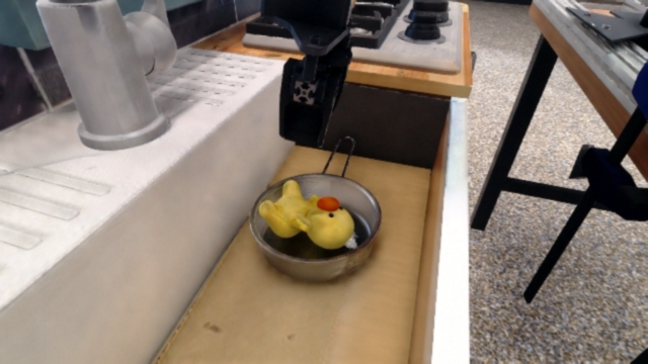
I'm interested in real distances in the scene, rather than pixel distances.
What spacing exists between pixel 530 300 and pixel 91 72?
16.27 inches

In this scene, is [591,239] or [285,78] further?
[591,239]

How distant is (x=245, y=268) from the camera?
261 millimetres

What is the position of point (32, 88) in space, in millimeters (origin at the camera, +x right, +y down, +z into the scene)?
(-185, -59, 225)

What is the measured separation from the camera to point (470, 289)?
77.2 cm

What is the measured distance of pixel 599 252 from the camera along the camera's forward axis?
2.861 ft

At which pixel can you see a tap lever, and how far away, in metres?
(167, 53), 0.221 metres

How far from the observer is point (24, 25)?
0.188 meters

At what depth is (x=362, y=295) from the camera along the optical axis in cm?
23.9

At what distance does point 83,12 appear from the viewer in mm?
169

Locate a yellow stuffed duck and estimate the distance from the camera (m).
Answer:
[326,215], 0.256 m

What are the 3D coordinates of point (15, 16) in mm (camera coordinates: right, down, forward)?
(-160, -86, 185)

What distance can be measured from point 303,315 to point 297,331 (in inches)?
0.43

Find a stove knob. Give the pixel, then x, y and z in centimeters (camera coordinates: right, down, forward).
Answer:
(422, 31), at (9.8, -14.9, 35.3)

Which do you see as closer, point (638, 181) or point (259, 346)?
point (259, 346)

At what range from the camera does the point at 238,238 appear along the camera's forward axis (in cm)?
28.5

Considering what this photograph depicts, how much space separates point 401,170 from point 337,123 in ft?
0.259

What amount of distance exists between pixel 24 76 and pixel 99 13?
90mm

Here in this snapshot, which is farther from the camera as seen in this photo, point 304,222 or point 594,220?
point 594,220

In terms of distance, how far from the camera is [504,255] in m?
0.855
